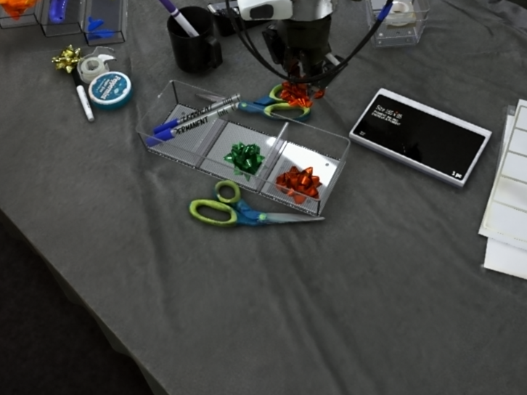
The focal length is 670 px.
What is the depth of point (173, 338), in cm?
92.9
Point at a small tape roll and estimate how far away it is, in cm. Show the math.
Location: (92, 62)
Opposite edges: (80, 76), (114, 50)
Span in pixels = sqrt((114 - 80)**2 + (76 - 50)**2) = 43 px
Physical span ~ 8.2 cm
Distance = focal length * physical span / span in pixels = 670 * 8.2 / 43 = 127.8 cm
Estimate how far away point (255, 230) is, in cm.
102.4
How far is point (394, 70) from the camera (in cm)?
120.2
